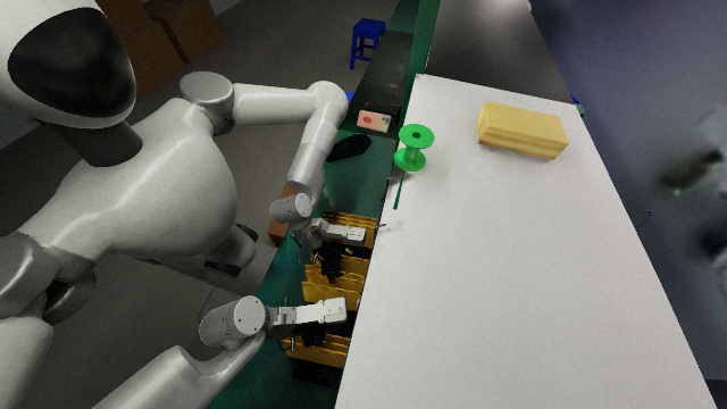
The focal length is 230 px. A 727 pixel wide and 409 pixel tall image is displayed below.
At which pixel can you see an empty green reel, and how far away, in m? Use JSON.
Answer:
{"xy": [412, 163], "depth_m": 0.494}

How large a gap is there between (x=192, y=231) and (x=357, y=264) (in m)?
0.439

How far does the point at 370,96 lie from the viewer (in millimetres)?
1437

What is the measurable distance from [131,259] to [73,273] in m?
1.735

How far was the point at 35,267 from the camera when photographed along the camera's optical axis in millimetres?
298

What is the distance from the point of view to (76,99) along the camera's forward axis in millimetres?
265

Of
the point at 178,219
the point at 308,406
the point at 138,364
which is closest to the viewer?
the point at 178,219

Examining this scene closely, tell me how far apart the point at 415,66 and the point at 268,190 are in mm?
1597

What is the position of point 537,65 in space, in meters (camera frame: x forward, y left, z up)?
(0.803, -0.598, 0.477)

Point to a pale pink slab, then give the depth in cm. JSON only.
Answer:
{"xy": [372, 119], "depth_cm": 124.1}

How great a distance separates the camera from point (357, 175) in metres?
1.075

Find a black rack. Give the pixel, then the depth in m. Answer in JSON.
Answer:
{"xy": [300, 365], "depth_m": 0.652}

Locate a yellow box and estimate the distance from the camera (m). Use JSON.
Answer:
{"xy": [523, 132], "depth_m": 0.493}

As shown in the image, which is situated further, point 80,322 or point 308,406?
point 80,322

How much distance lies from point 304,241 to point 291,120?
32.8 centimetres

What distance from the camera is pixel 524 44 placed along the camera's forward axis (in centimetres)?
89.5

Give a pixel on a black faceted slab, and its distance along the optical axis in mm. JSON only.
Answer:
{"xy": [361, 141], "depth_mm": 1169}

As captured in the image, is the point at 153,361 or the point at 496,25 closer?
the point at 153,361

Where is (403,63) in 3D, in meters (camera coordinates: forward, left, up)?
(1.674, -0.288, 1.012)

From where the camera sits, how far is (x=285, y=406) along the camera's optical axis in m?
0.621

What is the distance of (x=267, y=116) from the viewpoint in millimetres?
597

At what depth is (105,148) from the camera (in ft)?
1.164
